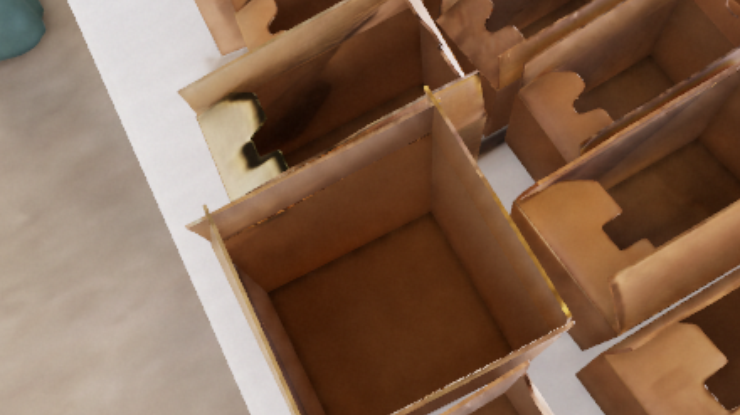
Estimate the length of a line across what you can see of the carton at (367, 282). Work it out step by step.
Real size ~ 18.5 cm
Opposite edges: (257, 342), (506, 208)
Size in the image = sqrt((506 - 257)**2 + (342 - 208)**2) = 283 px
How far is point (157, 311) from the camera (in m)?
1.49
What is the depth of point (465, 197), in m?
0.62
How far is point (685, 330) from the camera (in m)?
0.56
